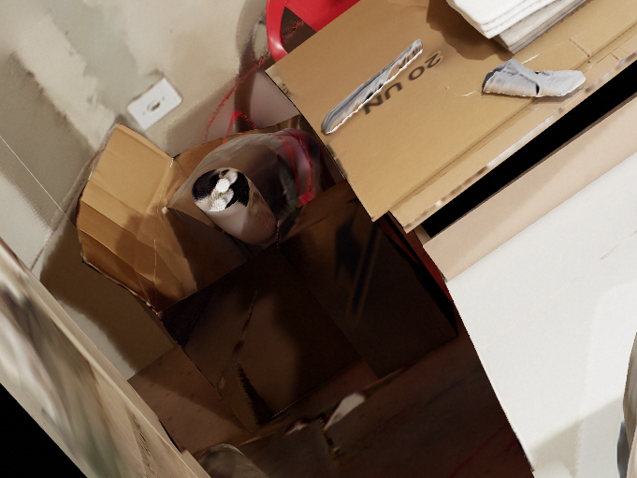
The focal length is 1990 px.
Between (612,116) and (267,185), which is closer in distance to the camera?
(612,116)

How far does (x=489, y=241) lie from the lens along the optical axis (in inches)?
121.17

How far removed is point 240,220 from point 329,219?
0.242 metres

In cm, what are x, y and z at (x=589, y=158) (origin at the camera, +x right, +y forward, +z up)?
(41.7, 305.3, 12.4)

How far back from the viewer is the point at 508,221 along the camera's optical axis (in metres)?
3.069

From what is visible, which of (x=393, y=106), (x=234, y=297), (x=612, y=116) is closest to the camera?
(x=612, y=116)

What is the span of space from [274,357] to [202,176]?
0.637m

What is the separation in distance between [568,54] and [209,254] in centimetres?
182.3

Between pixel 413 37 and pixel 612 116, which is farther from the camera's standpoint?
pixel 413 37

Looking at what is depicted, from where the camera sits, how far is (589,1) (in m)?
3.122

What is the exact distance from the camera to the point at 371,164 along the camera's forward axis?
3128mm

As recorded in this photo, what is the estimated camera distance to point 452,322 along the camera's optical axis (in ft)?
14.126

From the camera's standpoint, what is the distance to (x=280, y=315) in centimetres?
434.9

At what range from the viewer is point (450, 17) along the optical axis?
3.361 meters

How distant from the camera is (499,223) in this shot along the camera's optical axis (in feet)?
10.065

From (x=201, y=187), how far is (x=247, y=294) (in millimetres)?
464

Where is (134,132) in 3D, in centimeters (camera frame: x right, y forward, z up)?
(-43.3, 466.6, 25.0)
